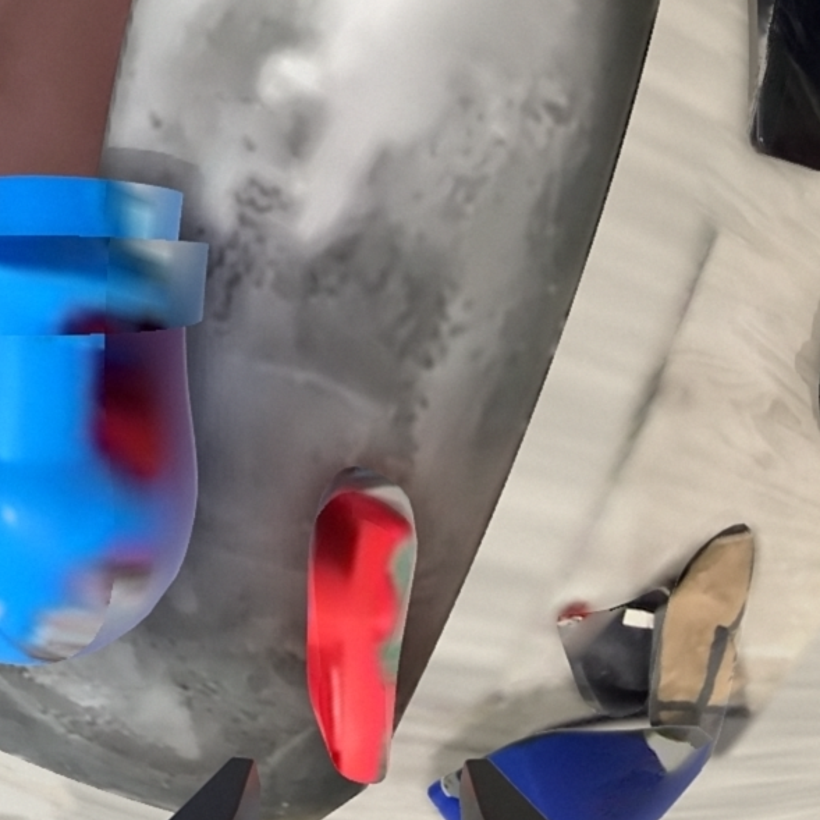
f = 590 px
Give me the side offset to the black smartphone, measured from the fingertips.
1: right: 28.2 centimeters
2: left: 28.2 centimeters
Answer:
1
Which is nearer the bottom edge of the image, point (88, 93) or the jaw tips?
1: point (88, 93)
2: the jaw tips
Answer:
2
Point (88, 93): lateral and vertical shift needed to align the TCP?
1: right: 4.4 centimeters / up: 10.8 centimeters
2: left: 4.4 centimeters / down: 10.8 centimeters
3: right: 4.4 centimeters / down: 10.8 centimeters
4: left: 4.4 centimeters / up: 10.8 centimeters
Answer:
4
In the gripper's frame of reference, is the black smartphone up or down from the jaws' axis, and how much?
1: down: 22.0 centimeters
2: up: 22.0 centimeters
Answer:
2
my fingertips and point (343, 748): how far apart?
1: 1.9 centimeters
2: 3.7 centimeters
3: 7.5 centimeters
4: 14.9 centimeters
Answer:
1
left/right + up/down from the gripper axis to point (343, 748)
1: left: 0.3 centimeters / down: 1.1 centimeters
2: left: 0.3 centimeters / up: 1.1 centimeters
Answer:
1
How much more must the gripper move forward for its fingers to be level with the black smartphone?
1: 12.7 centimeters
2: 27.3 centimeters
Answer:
2
